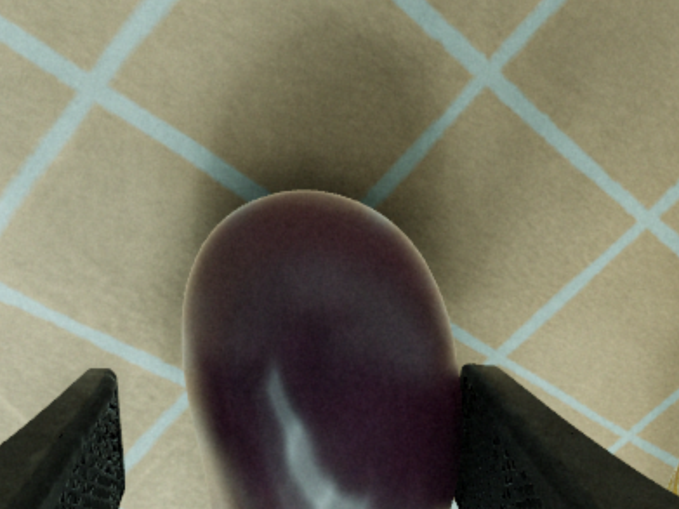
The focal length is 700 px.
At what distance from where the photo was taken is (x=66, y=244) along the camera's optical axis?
114mm

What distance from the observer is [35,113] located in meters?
0.101

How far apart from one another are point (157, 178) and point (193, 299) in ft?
0.082

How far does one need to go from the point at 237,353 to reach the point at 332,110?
0.143 feet

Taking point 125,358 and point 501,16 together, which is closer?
point 501,16

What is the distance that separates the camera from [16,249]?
0.368 feet

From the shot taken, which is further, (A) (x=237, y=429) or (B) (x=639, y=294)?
(B) (x=639, y=294)

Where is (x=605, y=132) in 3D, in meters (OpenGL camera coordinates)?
(0.046, 0.021, -0.125)

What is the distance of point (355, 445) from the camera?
0.092m

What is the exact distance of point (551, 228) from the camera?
13.4cm

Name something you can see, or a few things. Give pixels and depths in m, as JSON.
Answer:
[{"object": "purple eggplant", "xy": [375, 469], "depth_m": 0.095}]

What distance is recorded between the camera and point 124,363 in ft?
0.425

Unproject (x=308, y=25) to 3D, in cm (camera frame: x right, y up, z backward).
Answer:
(-0.5, 3.4, -10.3)

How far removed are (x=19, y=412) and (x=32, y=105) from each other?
62 millimetres

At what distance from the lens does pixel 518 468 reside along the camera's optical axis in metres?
0.094

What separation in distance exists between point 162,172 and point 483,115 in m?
0.054

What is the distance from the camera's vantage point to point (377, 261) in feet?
0.302

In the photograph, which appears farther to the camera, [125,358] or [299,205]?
[125,358]
